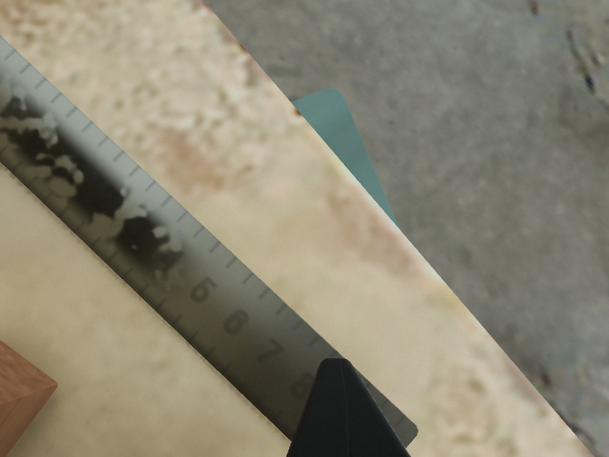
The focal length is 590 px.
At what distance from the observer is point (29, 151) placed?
0.133 meters

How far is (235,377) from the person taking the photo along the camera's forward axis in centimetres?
12.8

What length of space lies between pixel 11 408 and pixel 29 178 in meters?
0.051

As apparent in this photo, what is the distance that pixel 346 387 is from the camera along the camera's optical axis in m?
0.088

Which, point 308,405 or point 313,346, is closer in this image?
point 308,405

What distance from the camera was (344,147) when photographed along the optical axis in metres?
0.475

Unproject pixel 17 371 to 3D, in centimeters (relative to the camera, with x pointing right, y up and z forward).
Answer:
(-5.7, -2.8, 11.8)

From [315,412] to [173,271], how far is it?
6.1cm

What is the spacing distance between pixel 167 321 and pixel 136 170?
1.35 inches

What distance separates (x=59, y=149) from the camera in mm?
133

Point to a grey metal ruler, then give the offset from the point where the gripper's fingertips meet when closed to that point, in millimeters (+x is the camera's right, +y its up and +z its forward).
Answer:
(57, 157), offset (-61, 43, 29)

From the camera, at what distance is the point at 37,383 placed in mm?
119

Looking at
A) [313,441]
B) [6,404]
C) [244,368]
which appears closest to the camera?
[313,441]

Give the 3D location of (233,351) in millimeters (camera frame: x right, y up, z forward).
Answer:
(-15, -27, 129)

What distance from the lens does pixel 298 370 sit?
0.128 m

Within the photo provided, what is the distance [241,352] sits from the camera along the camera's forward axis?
0.129m

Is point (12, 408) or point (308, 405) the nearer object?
point (308, 405)
